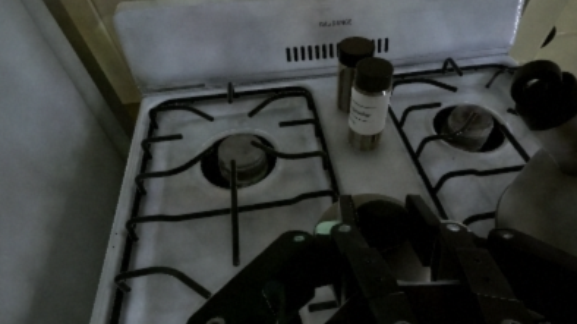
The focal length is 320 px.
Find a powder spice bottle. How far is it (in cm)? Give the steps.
Position in the image: (369, 123)
Edges: (360, 152), (377, 57)
Size in the image = sqrt((377 - 360)^2 + (152 - 57)^2) = 97 px
Physical size: about 11.0 cm
Depth = focal length * physical size / size in the image = 320 * 11.0 / 97 = 36.3 cm
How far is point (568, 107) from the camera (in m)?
0.185
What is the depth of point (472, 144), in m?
0.453
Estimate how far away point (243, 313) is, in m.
0.085
